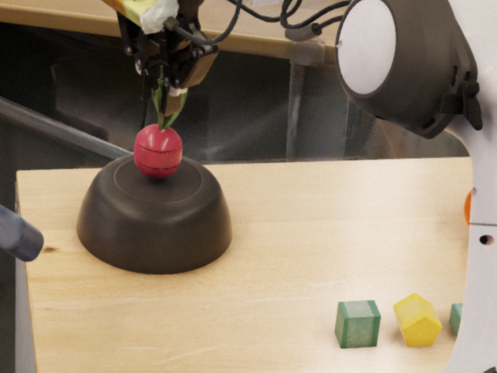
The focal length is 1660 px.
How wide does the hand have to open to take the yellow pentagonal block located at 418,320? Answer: 0.04 meters.
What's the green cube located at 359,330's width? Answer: 0.05 meters.
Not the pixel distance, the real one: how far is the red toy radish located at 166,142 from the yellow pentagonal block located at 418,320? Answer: 0.32 meters.
